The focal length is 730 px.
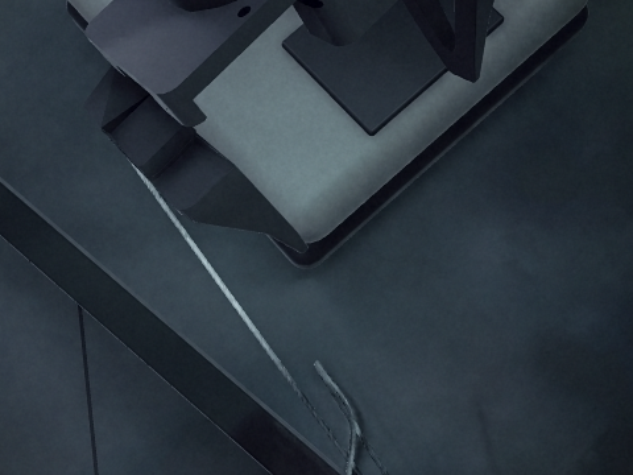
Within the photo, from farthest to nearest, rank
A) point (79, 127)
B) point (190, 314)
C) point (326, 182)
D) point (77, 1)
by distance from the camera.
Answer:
point (79, 127) > point (190, 314) > point (77, 1) > point (326, 182)

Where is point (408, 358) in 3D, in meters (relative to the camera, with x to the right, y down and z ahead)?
(0.115, 0.151, 0.915)

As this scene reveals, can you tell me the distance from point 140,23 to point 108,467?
0.802 metres

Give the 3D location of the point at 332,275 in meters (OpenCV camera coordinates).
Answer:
(0.021, 0.049, 0.941)

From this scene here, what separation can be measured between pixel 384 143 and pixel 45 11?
1.895ft

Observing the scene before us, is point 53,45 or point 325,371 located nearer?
point 325,371

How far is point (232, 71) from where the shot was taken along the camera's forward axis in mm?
805

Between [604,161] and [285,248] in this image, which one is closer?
[285,248]

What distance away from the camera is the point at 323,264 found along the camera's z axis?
944mm

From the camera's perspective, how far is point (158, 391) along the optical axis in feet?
3.011

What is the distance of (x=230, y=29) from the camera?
184 millimetres

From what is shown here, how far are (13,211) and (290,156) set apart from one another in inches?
12.92

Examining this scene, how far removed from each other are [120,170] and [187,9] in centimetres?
81.9

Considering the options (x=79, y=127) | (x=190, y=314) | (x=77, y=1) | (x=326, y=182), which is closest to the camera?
(x=326, y=182)

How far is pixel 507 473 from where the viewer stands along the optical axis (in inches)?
34.70

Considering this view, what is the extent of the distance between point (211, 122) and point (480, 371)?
0.447m

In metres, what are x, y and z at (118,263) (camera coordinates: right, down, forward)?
(-0.263, 0.034, 0.956)

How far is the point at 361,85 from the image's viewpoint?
788 millimetres

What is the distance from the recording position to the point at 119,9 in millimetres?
220

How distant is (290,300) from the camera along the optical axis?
3.071 feet

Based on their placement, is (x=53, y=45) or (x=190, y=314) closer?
(x=190, y=314)

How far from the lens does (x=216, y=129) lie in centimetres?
79.6

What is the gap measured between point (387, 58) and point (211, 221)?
0.624m
